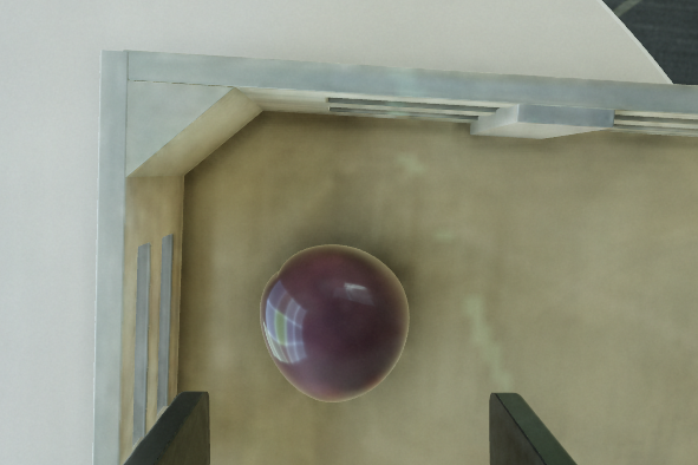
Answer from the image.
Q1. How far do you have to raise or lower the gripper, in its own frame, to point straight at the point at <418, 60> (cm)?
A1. 10.9 cm up

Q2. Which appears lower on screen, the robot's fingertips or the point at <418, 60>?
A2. the robot's fingertips

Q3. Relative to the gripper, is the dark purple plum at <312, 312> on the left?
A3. yes

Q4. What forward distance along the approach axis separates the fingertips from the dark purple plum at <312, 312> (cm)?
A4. 2.6 cm

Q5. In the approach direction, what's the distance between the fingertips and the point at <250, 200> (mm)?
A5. 73 mm

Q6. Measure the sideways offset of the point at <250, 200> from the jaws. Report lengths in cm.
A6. 4.1 cm left

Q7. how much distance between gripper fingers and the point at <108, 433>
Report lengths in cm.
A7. 8.3 cm

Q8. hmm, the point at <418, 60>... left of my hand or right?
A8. right

